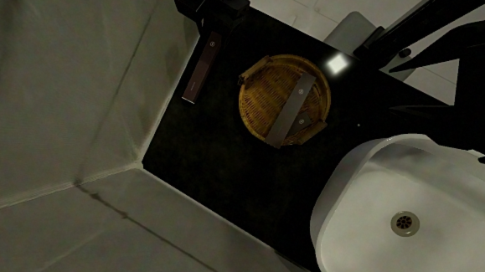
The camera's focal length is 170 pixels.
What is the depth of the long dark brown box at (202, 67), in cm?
41.9
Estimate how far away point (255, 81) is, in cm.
42.4
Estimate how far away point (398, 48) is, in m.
0.704
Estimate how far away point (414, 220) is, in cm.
39.3
